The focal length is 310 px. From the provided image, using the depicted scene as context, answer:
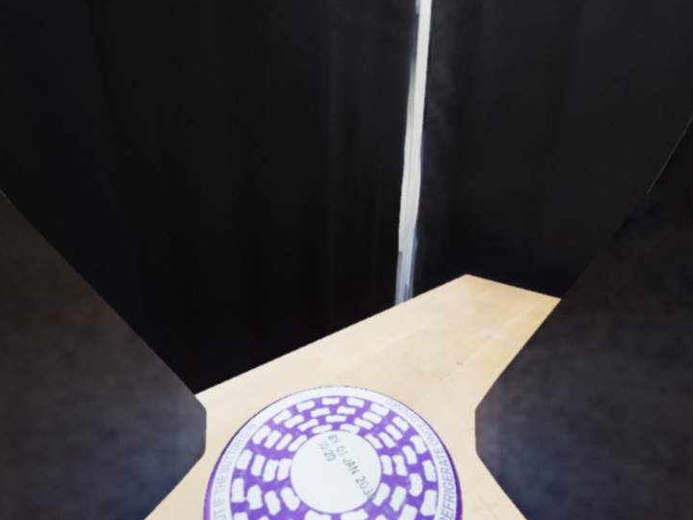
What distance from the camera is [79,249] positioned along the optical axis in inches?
15.57

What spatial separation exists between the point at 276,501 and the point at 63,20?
1.604 feet

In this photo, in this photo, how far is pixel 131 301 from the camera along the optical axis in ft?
1.442

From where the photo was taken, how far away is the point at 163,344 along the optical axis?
1.569ft

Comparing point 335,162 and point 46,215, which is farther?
point 335,162

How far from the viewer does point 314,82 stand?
596 millimetres

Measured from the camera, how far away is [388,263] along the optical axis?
0.841 meters

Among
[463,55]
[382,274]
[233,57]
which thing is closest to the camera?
[233,57]

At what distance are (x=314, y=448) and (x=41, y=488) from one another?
61 mm

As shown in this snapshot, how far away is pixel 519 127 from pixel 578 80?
4.07 inches

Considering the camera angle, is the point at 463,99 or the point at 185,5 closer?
the point at 185,5

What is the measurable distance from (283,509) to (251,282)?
57.0 cm

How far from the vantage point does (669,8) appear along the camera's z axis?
40.8 centimetres

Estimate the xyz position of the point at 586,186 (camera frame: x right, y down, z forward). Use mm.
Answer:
(396, -119, 503)

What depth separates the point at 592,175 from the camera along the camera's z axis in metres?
0.495

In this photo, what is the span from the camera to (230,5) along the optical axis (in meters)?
0.487

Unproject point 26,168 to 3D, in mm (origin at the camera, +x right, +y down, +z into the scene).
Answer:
(-348, -99, 349)

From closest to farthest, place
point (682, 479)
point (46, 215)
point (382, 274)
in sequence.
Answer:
point (682, 479) → point (46, 215) → point (382, 274)

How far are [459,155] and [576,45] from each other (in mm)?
258

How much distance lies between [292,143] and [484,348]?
1.579ft

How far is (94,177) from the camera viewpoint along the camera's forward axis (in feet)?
1.248

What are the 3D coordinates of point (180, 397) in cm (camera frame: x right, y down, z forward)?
(-3.8, 3.2, 7.2)
